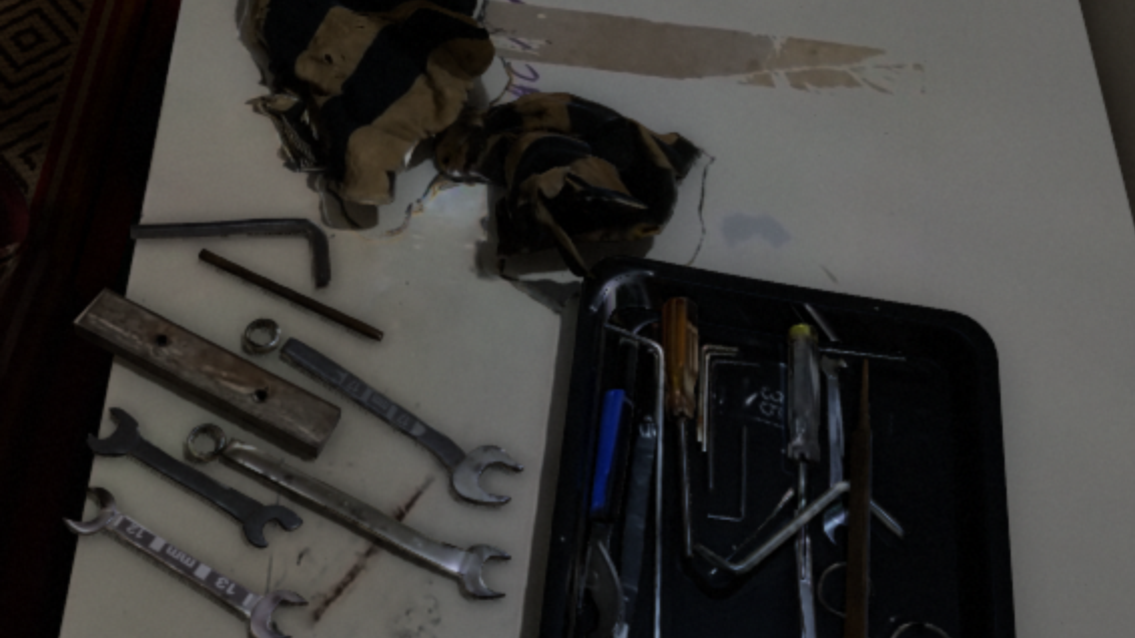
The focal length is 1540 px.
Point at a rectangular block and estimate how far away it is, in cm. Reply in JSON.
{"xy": [249, 382], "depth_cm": 91.4}
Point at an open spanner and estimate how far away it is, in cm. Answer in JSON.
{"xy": [147, 546], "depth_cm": 85.9}
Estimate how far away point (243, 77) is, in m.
1.06
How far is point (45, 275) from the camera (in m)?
1.32
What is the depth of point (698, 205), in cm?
106.6
